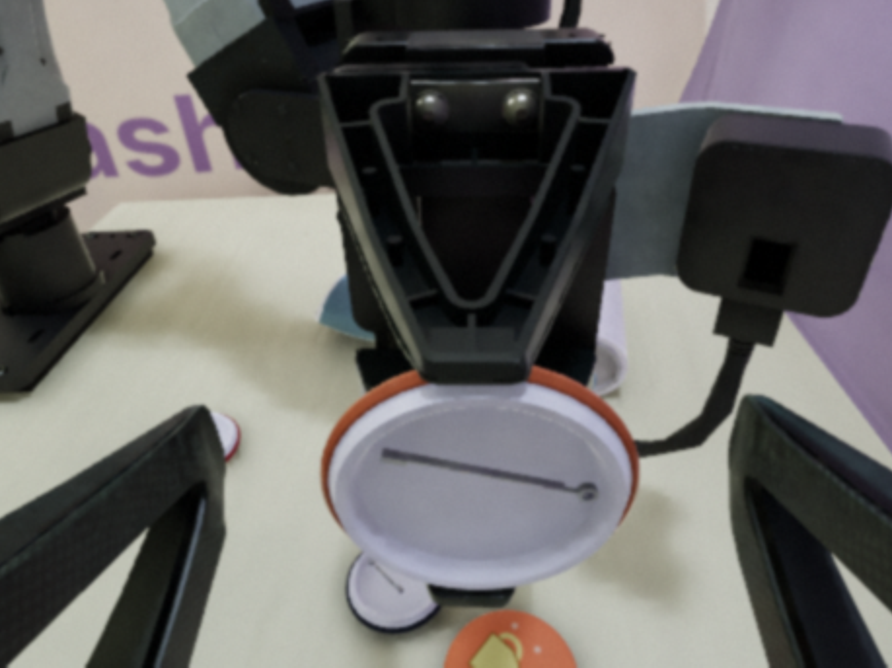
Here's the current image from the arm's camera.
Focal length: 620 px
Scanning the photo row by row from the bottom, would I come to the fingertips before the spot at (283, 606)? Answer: no
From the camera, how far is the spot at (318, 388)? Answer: about 378mm
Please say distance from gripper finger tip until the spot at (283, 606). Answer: about 208mm
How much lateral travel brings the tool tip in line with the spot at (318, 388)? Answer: left by 88mm
